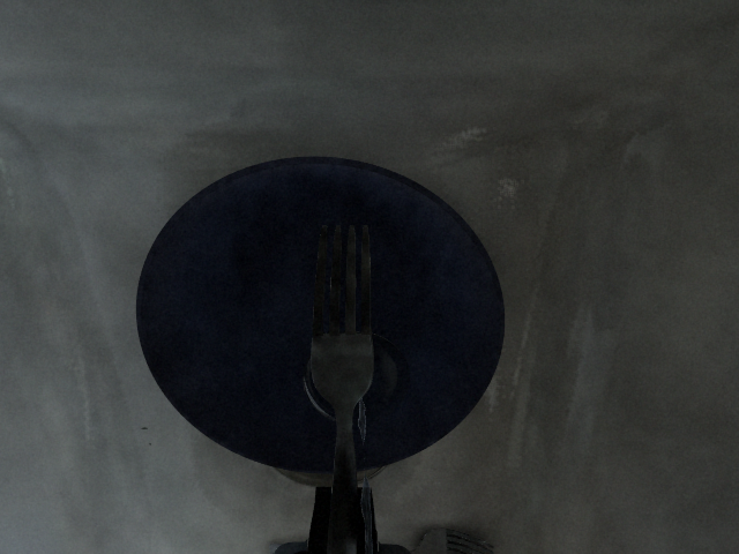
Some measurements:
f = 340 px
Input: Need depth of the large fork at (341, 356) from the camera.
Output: 14.5 cm.
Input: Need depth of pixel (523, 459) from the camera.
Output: 26.6 cm.
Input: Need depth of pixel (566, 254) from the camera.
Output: 21.5 cm.
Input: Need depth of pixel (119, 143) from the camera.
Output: 18.3 cm.
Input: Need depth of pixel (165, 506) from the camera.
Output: 26.6 cm.
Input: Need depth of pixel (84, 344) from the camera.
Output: 21.6 cm.
